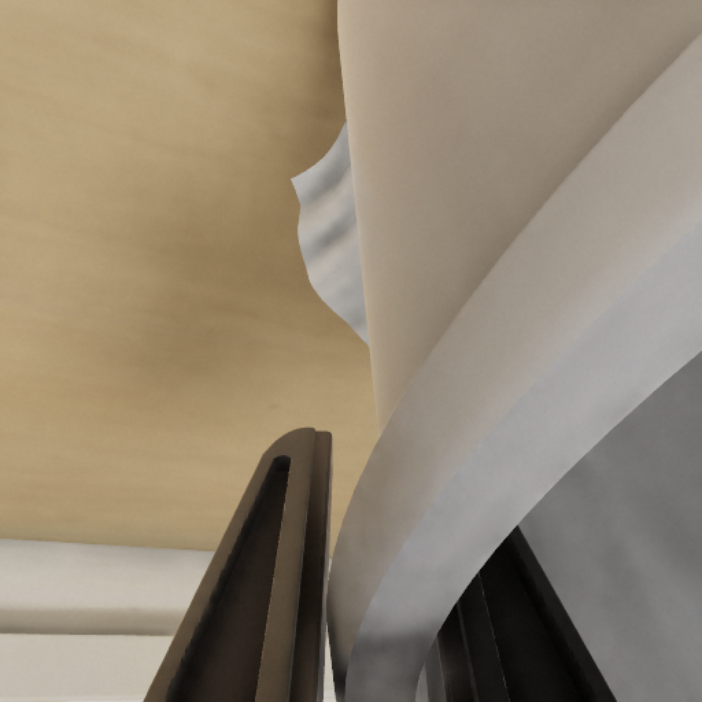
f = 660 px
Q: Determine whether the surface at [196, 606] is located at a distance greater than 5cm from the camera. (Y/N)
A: Y
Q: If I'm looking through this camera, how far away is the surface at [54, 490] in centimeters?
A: 50cm from the camera.
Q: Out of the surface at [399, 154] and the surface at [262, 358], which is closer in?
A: The closer one is the surface at [399, 154].
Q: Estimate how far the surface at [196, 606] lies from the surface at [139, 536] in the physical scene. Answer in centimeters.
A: The distance is about 54cm.
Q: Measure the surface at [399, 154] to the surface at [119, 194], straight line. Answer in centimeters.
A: They're about 27cm apart.
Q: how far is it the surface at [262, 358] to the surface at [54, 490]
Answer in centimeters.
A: My estimate is 21cm.
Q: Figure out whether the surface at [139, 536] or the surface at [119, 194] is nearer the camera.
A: Should be the surface at [119, 194].
